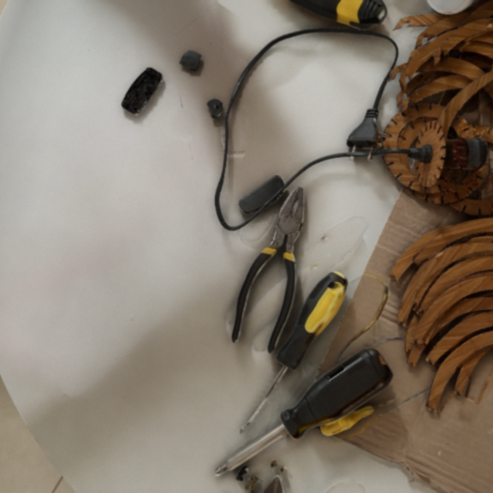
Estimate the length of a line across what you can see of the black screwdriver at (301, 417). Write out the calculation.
Physical size ≈ 18.2 cm
Opposite edges: (215, 477), (385, 360)
Apparent size = √((385 − 215)² + (477 − 360)²) = 206 px
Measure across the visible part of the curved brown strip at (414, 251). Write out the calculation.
Physical size ≈ 6.9 cm
Opposite edges: (390, 276), (441, 226)
Apparent size = √((441 − 390)² + (276 − 226)²) = 71 px
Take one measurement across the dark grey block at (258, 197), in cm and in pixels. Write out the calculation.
Physical size ≈ 5.0 cm
Opposite edges: (241, 210), (284, 180)
Apparent size = √((284 − 241)² + (210 − 180)²) = 52 px
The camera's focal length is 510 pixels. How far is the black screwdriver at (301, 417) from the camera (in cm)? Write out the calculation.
Depth = focal length × physical size / apparent size = 510 × 18.2 / 206 = 45.1 cm
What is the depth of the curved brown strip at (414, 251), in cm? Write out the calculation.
Depth = focal length × physical size / apparent size = 510 × 6.9 / 71 = 49.6 cm
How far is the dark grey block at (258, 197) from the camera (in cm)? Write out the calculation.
Depth = focal length × physical size / apparent size = 510 × 5.0 / 52 = 49.0 cm
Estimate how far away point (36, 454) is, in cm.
119.0
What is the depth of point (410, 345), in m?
0.470
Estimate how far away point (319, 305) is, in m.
0.451
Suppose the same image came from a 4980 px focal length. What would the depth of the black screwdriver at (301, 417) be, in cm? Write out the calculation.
Depth = focal length × physical size / apparent size = 4980 × 18.2 / 206 = 440.0 cm
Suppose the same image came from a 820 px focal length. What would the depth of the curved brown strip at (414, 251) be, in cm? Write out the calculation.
Depth = focal length × physical size / apparent size = 820 × 6.9 / 71 = 79.7 cm
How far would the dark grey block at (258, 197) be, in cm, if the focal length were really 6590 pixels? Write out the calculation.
Depth = focal length × physical size / apparent size = 6590 × 5.0 / 52 = 633.7 cm
